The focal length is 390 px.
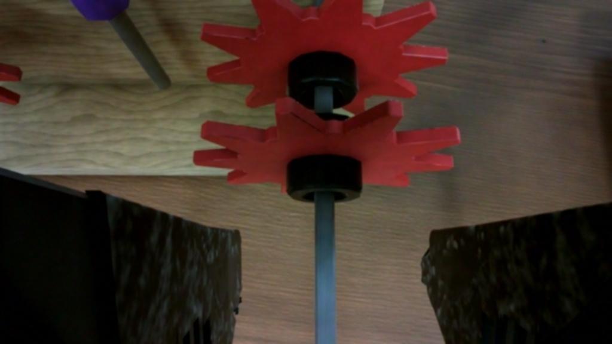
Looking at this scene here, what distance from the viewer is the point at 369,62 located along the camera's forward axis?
0.131 m

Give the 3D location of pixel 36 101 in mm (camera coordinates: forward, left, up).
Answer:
(196, 136, 36)

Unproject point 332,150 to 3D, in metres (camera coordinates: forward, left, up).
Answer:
(0.111, -0.008, 0.006)

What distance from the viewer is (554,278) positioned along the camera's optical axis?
0.154 feet

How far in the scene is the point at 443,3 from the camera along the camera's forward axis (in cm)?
22.7

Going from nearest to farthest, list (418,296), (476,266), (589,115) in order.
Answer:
(476,266)
(418,296)
(589,115)

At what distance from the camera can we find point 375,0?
139 millimetres

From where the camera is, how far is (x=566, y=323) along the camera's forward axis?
45 mm

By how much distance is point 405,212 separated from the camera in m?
0.193

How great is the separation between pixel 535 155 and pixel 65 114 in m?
0.240

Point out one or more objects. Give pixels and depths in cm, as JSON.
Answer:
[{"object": "wheel", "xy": [315, 143], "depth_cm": 10.6}]

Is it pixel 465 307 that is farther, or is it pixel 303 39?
pixel 303 39

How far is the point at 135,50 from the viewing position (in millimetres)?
145

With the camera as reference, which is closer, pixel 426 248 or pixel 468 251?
pixel 468 251

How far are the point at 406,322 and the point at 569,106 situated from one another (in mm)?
144

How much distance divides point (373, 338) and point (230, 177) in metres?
0.100

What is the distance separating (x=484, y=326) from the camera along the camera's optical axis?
0.068 m

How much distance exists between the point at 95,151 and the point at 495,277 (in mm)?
185
